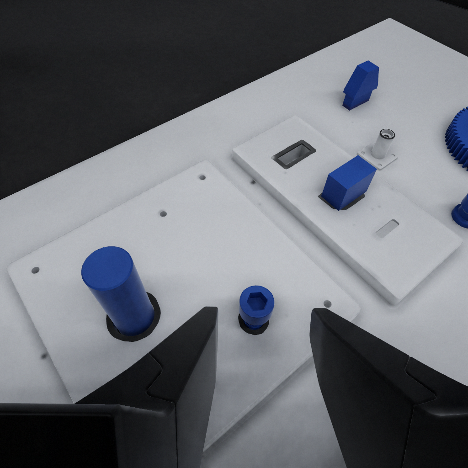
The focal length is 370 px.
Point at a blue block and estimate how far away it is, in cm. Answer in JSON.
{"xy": [357, 180], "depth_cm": 17.2}
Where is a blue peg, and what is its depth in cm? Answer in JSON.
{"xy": [123, 302], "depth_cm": 12.2}
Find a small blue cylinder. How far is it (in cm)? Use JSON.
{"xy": [260, 297], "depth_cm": 14.0}
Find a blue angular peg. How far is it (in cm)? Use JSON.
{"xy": [356, 85], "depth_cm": 22.7}
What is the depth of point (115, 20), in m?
0.318
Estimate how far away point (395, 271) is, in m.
0.164
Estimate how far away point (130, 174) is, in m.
0.206
